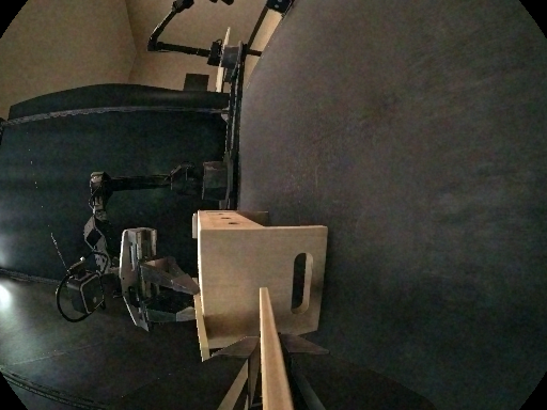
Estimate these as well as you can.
Relative to the camera, point [254, 216] sits at a depth of 392 mm.
Of the pale yellow strip @ [200, 316] and point [150, 205], the lower depth value goes to the pale yellow strip @ [200, 316].
Point [389, 277] lies at roughly 143 mm from the camera.
Between the pale yellow strip @ [200, 316] and point [432, 56], the distance is 281 mm.
